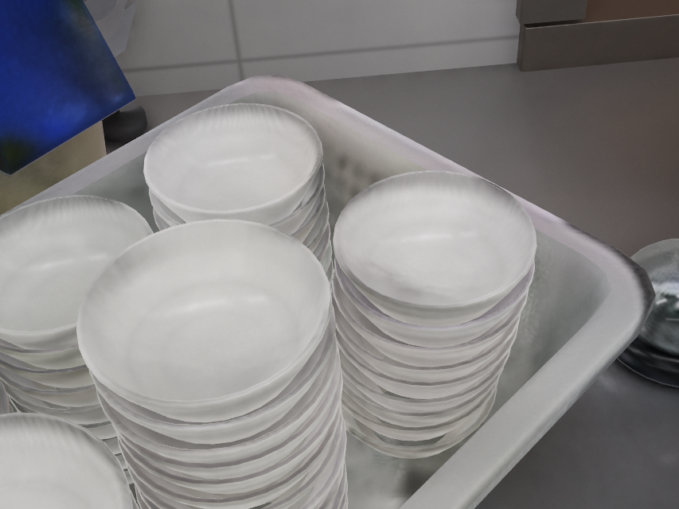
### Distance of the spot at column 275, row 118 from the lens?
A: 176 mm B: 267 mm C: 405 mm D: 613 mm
C: 405 mm

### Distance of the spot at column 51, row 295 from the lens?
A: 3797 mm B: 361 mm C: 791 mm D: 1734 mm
B: 361 mm

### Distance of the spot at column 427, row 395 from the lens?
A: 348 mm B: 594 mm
A: 348 mm

